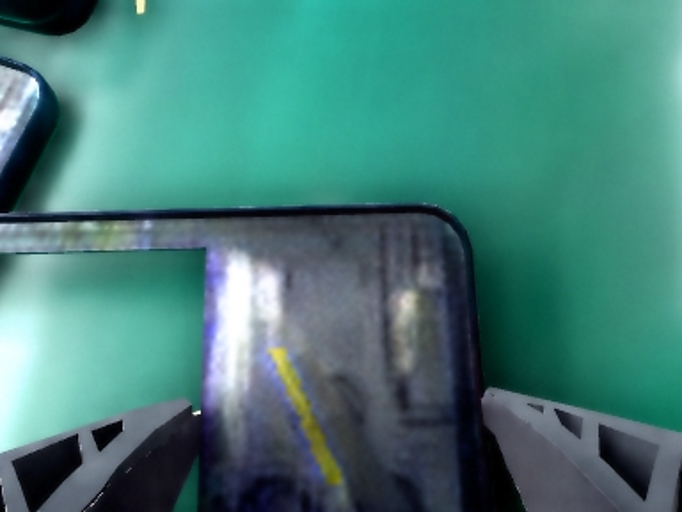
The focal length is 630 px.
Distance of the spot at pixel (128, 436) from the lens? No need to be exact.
The distance between the lens and the spot at pixel (128, 436) is 10 cm.
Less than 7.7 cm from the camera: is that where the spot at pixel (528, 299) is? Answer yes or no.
No
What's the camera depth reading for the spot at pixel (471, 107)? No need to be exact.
Looking through the camera, the spot at pixel (471, 107) is about 17 cm away.
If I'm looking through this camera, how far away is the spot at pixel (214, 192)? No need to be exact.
By my estimate, the spot at pixel (214, 192) is 16 cm from the camera.
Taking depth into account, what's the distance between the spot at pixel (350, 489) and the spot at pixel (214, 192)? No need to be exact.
distance from the spot at pixel (350, 489) to the spot at pixel (214, 192) is roughly 8 cm
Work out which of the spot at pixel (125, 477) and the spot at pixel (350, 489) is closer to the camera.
For the spot at pixel (125, 477) versus the spot at pixel (350, 489), closer to the camera is the spot at pixel (125, 477).
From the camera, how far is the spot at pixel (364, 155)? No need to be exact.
The range from the camera to the spot at pixel (364, 155) is 17 cm.
